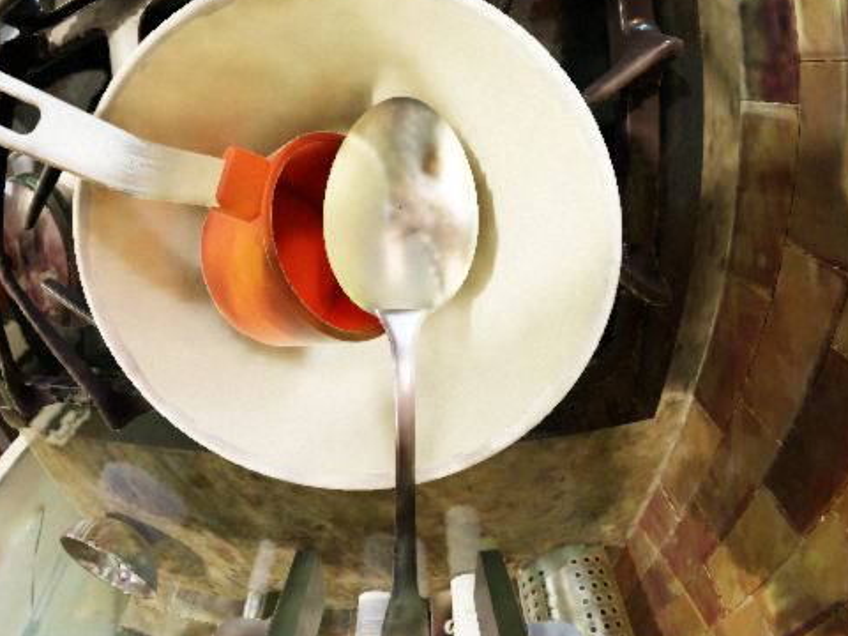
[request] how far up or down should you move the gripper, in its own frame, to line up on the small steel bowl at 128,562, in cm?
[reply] down 20.4 cm
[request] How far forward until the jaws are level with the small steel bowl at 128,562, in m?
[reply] ~0.160 m
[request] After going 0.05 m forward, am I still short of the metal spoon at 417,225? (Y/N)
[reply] N
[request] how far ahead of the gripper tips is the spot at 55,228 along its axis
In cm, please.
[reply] ~7.6 cm
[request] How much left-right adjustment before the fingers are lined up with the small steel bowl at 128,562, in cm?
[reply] left 27.0 cm
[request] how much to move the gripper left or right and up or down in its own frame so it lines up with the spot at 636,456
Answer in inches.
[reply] right 7.2 in / down 2.7 in
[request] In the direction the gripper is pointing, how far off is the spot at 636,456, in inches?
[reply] ~6.7 in
